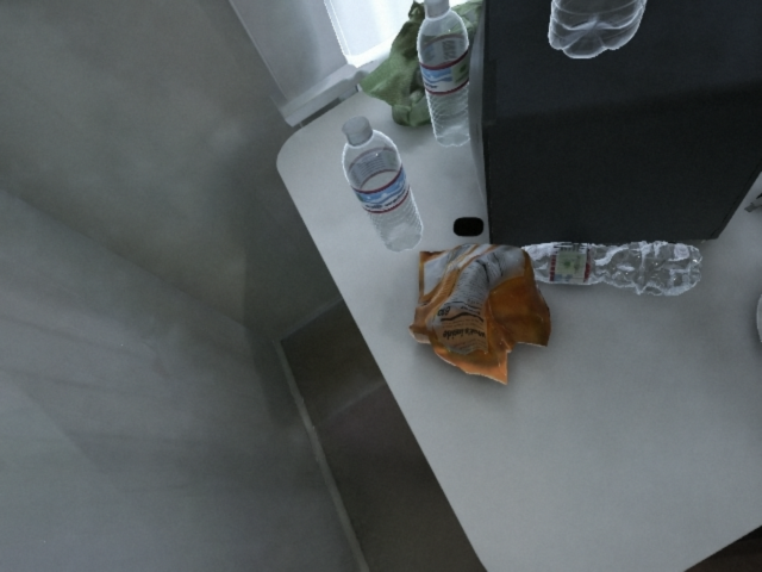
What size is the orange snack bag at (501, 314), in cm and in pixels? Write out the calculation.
Physical size ≈ 14.7 cm
Edges: (417, 302), (549, 321)
Size in the image = √((549 - 417)² + (321 - 302)²) = 133 px
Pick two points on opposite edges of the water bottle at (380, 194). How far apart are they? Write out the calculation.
Physical size ≈ 6.1 cm
Edges: (360, 205), (408, 181)
Size in the image = √((408 - 360)² + (205 - 181)²) = 54 px
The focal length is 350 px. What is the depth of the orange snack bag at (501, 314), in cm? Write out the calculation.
Distance = focal length × physical size / size in the image = 350 × 14.7 / 133 = 38.7 cm
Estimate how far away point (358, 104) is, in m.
0.676
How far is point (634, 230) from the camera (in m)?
0.363
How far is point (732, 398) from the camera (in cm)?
31.6
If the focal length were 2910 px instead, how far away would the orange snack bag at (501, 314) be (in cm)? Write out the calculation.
Distance = focal length × physical size / size in the image = 2910 × 14.7 / 133 = 321.6 cm
